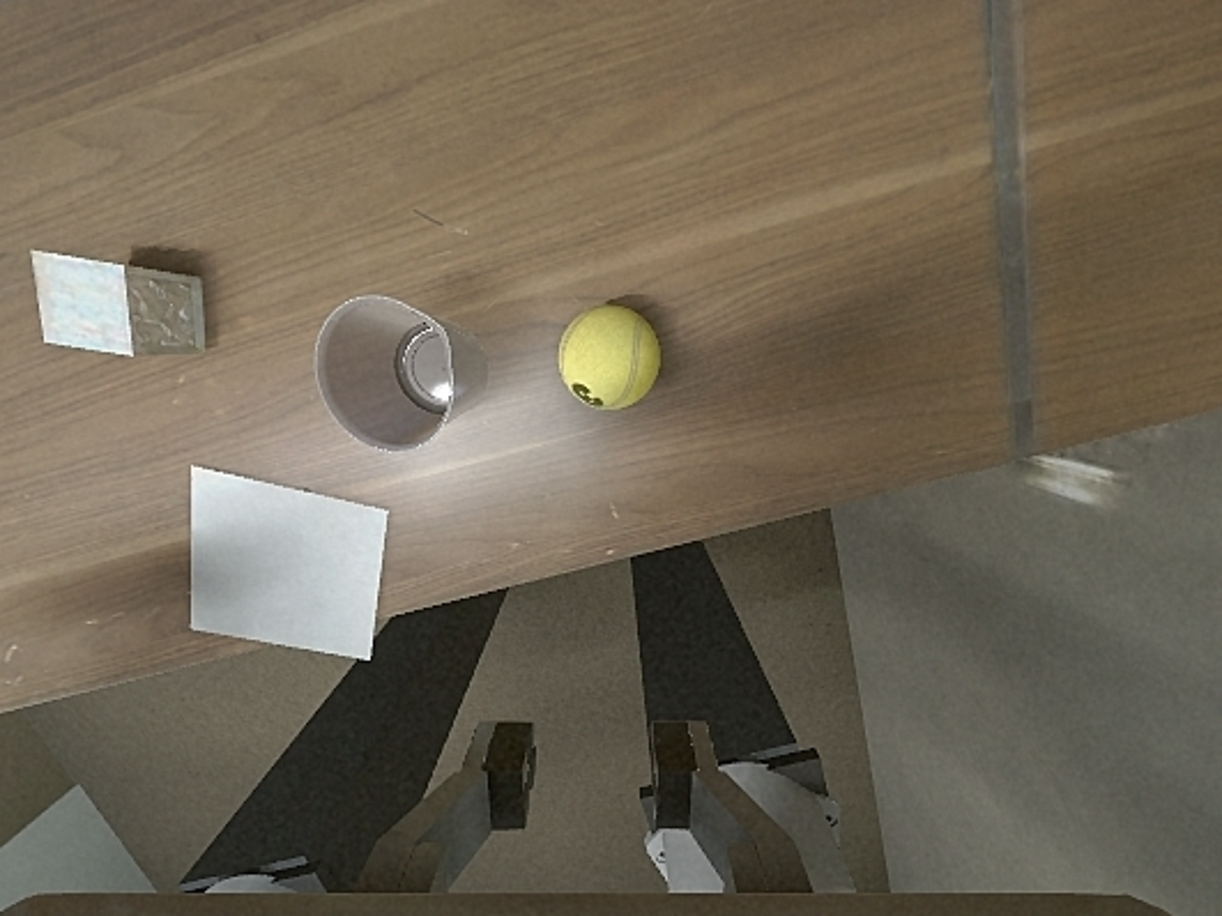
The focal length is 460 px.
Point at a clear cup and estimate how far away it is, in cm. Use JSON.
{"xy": [424, 369], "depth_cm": 33.4}
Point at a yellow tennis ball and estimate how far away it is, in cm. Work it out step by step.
Position in the image: (611, 362)
Opposite edges: (609, 306), (609, 409)
Size in the image = 409 − 306 = 103 px
Actual size ≈ 6.2 cm
Distance from the camera = focal length × actual size / size in the image = 460 × 6.2 / 103 = 27.7 cm
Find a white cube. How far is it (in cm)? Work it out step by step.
Position in the image: (77, 300)
Opposite edges: (110, 352), (124, 265)
Size in the image = √((124 − 110)² + (352 − 265)²) = 88 px
Actual size ≈ 5.3 cm
Distance from the camera = focal length × actual size / size in the image = 460 × 5.3 / 88 = 27.7 cm
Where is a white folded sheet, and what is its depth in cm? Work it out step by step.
Position in the image: (265, 535)
Opposite edges: (191, 547), (379, 580)
Size in the image = √((379 − 191)² + (580 − 547)²) = 191 px
Actual size ≈ 15.0 cm
Distance from the camera = focal length × actual size / size in the image = 460 × 15.0 / 191 = 36.1 cm
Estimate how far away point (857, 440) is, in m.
0.353
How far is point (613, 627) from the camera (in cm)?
138.8
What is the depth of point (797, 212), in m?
0.313
